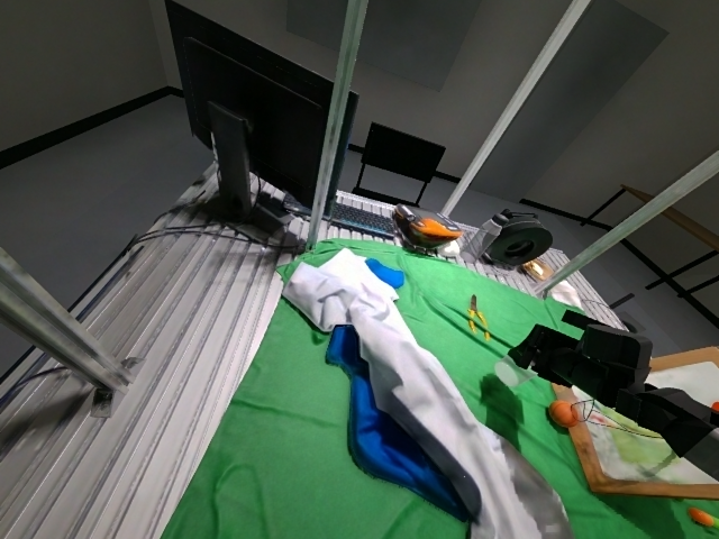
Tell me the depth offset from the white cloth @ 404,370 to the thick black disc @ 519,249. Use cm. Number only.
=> 52.0
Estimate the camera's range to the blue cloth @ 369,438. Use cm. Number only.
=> 46.8
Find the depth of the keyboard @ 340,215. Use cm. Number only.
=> 93.3
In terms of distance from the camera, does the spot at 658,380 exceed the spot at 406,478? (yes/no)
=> Yes
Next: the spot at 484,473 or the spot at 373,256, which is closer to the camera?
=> spot at 484,473
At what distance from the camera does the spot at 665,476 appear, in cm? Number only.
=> 47.2
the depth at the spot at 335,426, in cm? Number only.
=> 47.4
